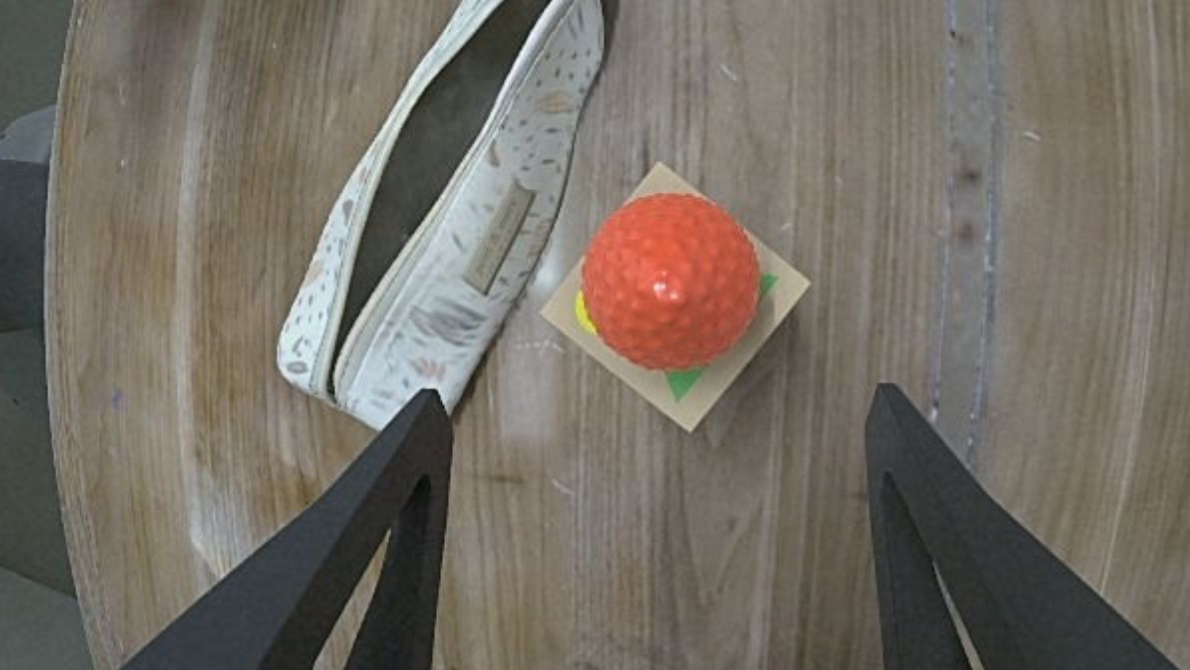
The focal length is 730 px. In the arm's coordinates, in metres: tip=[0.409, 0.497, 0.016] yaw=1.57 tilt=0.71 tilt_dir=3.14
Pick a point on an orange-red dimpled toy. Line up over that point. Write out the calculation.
Orange-red dimpled toy: at (660, 298)
Spot straight below the gripper: (663, 363)
Error right in the image ≈ 0.002 m
Error up in the image ≈ 0.019 m
Image right, in the arm's axes = (cos(yaw), sin(yaw)) = (cos(1.57), sin(1.57)) = (0.001, 1.000)
Image up, in the arm's axes = (-sin(yaw), cos(yaw)) = (-1.000, 0.001)
Move = error right * image right + error up * image up = 0.002 * (0.001, 1.000) + 0.019 * (-1.000, 0.001) = (-0.019, 0.002) m
Target = tip + move = (0.409, 0.497) + (-0.019, 0.002) = (0.390, 0.499) m
Length of the move = sqrt((-0.019)^2 + 0.002^2) = 0.019 m
Lined up already (within 0.02 m)? 0.019 < 0.02, so yes
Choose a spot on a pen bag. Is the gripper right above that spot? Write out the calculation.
Pen bag: at (513, 128)
Spot straight below the gripper: (663, 363)
Error right in the image ≈ -0.055 m
Error up in the image ≈ 0.073 m
Image right, in the arm's axes = (cos(yaw), sin(yaw)) = (cos(1.57), sin(1.57)) = (0.001, 1.000)
Image up, in the arm's axes = (-sin(yaw), cos(yaw)) = (-1.000, 0.001)
Move = error right * image right + error up * image up = -0.055 * (0.001, 1.000) + 0.073 * (-1.000, 0.001) = (-0.073, -0.055) m
Target = tip + move = (0.409, 0.497) + (-0.073, -0.055) = (0.336, 0.442) m
Length of the move = sqrt((-0.073)^2 + (-0.055)^2) = 0.091 m
Lined up (within 0.02 m)? 0.091 >= 0.02, so no
